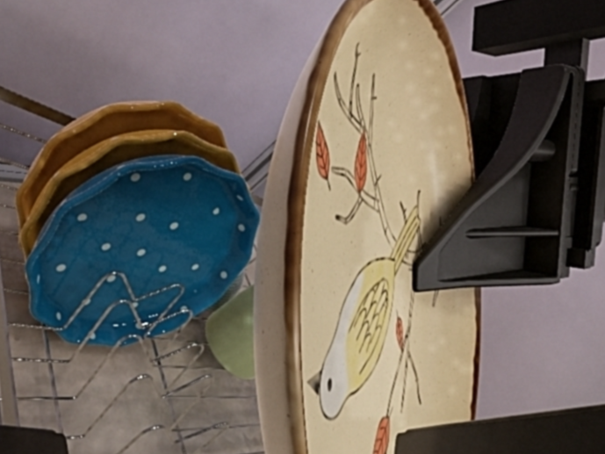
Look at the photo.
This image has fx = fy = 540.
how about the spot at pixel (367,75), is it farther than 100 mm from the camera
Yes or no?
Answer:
yes
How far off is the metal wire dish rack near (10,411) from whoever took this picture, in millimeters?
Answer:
261
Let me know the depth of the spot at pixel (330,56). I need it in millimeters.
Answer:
108
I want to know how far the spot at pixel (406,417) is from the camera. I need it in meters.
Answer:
0.221
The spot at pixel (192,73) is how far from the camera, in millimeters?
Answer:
657
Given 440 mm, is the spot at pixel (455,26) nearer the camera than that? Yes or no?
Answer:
no
